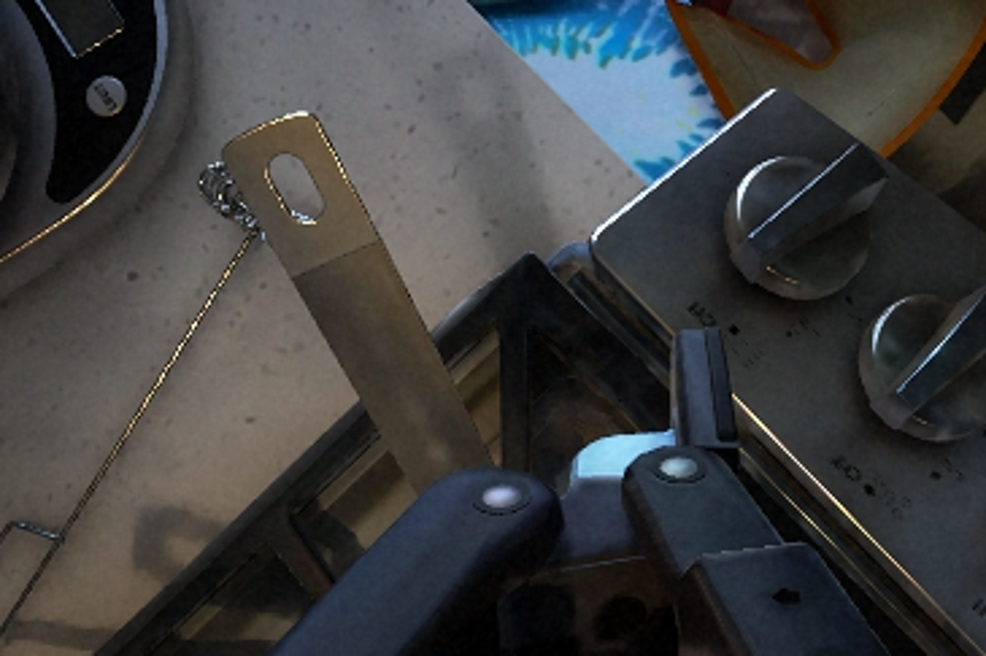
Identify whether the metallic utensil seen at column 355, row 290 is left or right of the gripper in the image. Left.
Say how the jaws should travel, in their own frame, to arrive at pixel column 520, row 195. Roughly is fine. 0.07 m left, 0.06 m down, 0.28 m forward.
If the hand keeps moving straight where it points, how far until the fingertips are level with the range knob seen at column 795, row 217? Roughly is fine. ~0.23 m.
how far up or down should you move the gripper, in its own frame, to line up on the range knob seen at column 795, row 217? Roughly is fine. 0.05 m down.
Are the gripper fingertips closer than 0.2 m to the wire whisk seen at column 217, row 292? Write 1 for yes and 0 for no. 0
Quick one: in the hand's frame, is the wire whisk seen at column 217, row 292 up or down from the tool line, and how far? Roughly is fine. 0.08 m down.
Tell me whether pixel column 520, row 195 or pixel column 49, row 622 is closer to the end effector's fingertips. Pixel column 520, row 195.
